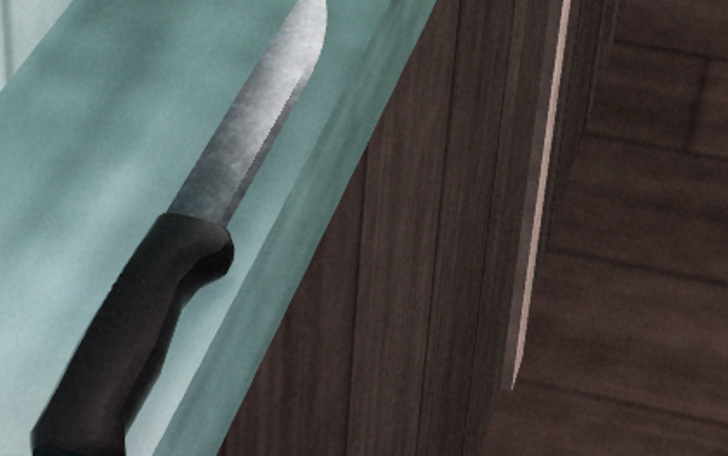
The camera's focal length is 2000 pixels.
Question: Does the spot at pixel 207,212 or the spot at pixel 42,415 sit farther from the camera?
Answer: the spot at pixel 207,212

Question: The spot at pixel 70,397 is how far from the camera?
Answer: 53 cm

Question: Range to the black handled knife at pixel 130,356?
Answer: 54 cm

